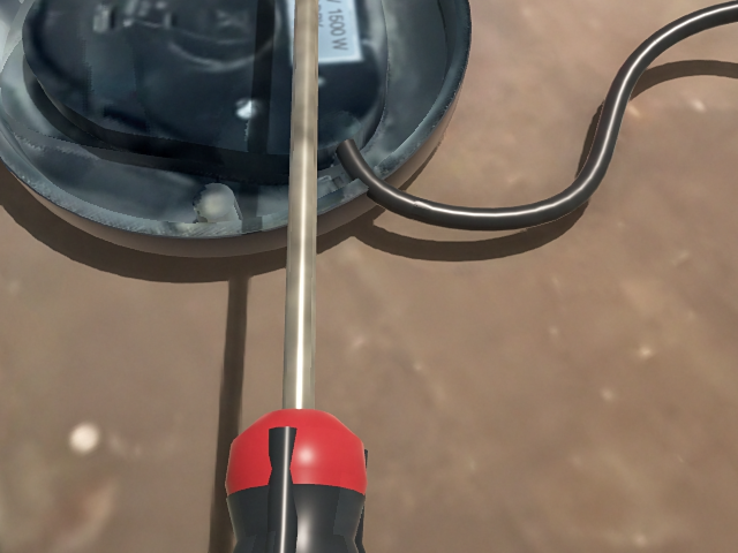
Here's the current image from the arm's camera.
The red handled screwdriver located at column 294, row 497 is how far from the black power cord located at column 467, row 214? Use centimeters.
Approx. 12.1 centimeters
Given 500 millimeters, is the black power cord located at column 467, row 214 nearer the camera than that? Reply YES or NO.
YES
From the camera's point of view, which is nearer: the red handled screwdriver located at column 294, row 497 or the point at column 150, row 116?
The red handled screwdriver located at column 294, row 497
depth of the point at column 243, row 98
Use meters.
Approx. 0.223 meters
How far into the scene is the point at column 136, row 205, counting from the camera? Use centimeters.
Approx. 22.0 centimeters
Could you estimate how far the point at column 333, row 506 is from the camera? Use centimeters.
Approx. 10.5 centimeters
